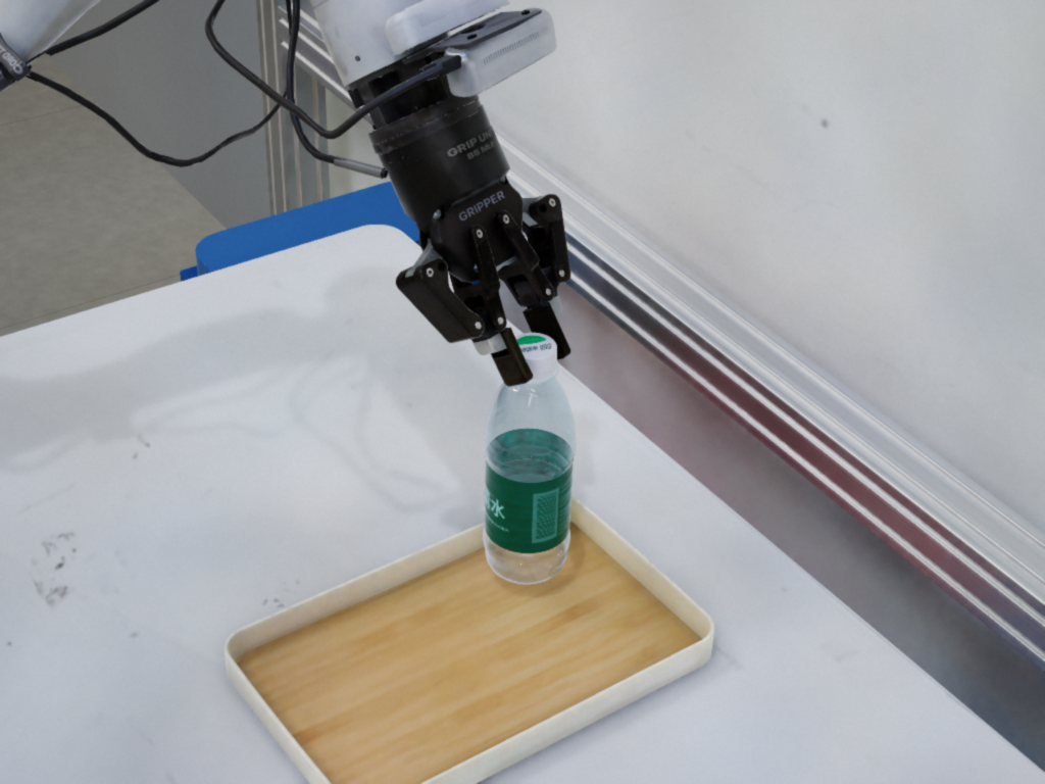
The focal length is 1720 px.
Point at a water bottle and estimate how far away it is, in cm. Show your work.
Location: (517, 482)
Opposite edges: (484, 473), (572, 474)
Apparent size = √((572 - 484)² + (474 - 473)²) = 88 px
Physical size ≈ 6.0 cm
Distance = focal length · physical size / apparent size = 1720 · 6.0 / 88 = 117.3 cm
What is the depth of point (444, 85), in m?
1.07
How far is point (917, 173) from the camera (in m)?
1.36
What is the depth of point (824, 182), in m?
1.46
